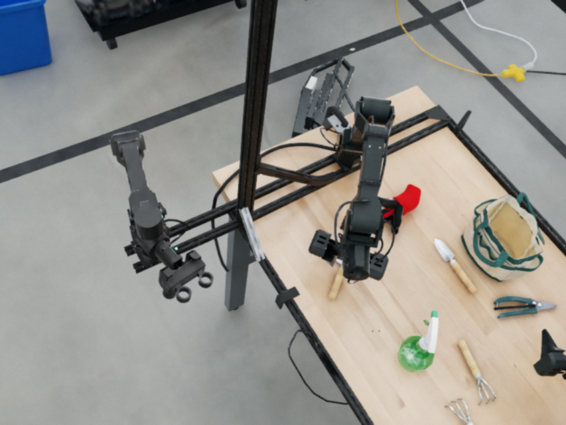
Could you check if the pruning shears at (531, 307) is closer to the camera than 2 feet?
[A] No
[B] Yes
[A] No
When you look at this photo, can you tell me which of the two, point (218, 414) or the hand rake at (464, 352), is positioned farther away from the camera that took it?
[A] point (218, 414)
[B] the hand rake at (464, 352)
[A] point (218, 414)
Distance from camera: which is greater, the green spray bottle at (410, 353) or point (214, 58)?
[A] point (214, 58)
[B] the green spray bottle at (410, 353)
[A] point (214, 58)
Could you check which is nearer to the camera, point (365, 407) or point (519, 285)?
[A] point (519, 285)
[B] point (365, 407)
[B] point (365, 407)
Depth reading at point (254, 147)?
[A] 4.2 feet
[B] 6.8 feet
[A] 4.2 feet
